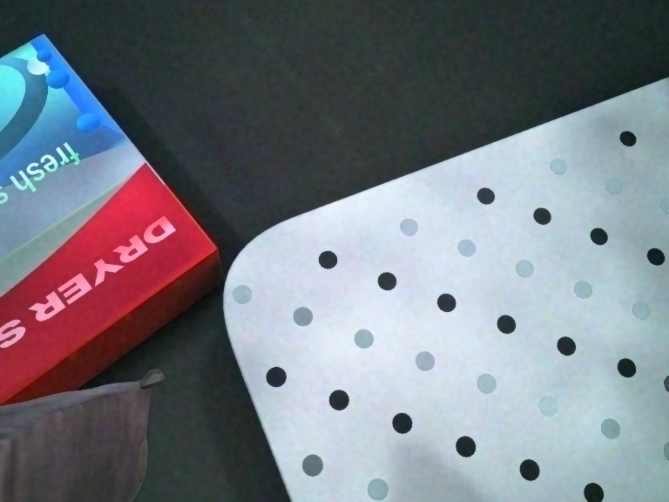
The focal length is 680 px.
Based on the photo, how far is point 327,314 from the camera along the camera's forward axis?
6.60 inches

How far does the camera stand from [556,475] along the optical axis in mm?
160

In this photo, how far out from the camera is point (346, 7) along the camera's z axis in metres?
0.232

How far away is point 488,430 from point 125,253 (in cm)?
9.8

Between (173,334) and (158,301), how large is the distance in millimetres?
23

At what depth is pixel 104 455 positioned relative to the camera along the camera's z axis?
62mm

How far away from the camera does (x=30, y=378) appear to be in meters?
0.157

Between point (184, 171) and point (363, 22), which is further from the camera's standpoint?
point (363, 22)

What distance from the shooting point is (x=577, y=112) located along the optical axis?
193 millimetres

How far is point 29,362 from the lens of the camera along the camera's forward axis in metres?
0.158

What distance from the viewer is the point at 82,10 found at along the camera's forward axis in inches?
8.76

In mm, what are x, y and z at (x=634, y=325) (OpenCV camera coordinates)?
(77, 19, 174)

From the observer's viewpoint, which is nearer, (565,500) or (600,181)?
(565,500)

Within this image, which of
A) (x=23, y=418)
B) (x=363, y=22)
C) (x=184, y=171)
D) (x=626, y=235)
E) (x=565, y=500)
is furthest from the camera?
(x=363, y=22)

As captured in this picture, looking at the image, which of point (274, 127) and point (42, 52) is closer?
point (42, 52)

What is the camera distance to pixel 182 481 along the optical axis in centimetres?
18.0

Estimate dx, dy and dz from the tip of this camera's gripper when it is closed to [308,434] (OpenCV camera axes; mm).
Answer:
(-14, 27, 84)

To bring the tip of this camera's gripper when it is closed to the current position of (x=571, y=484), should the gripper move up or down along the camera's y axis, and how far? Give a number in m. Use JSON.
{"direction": "down", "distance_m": 0.039}

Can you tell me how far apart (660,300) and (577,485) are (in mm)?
53

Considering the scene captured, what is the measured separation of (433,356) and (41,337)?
93 millimetres

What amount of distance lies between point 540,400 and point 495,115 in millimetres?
100

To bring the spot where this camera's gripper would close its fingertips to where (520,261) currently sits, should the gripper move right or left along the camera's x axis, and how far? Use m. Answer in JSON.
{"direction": "right", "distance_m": 0.040}

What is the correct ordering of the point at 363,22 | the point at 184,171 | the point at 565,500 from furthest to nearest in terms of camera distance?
the point at 363,22 > the point at 184,171 > the point at 565,500

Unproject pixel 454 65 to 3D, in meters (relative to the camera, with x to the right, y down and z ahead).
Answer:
(0.040, -0.062, 0.229)

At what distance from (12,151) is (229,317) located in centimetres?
7.1

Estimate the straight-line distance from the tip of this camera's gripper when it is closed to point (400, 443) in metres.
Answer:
0.091

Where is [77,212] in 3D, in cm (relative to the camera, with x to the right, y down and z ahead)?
(-6.4, -1.0, 17.0)
